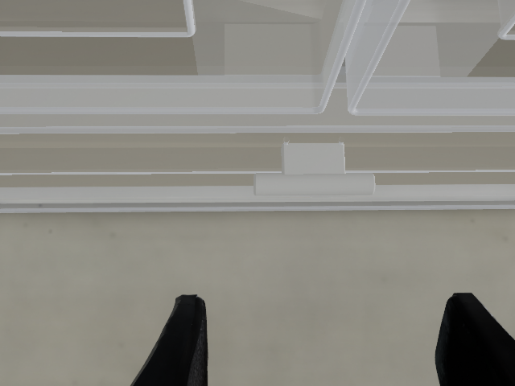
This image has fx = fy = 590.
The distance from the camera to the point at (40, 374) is 232 millimeters.
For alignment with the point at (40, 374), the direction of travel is left.
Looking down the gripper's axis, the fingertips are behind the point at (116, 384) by 58 millimeters.
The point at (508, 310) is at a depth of 244 millimeters.
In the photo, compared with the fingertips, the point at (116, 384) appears lower.
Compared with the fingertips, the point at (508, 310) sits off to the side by 88 millimeters right.
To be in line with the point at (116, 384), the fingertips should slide 70 millimeters left.
